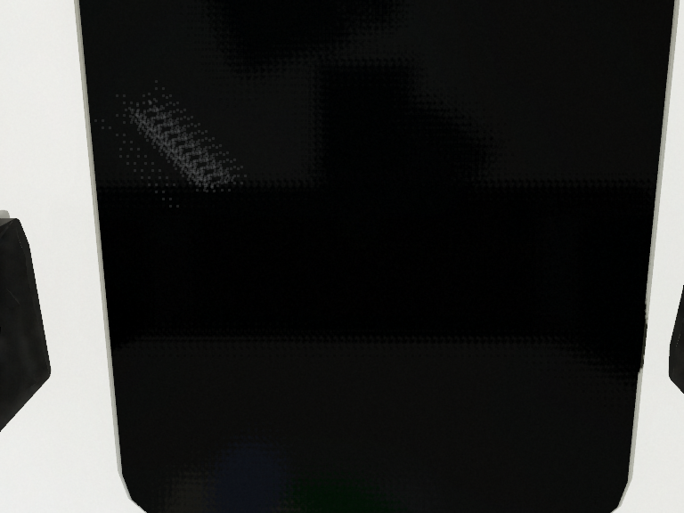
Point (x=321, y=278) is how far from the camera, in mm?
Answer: Maybe 79 mm.
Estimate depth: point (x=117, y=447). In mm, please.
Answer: I'd estimate 87 mm.
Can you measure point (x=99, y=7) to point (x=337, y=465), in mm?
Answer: Roughly 68 mm in a straight line.
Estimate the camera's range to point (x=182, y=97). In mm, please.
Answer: Its depth is about 75 mm.
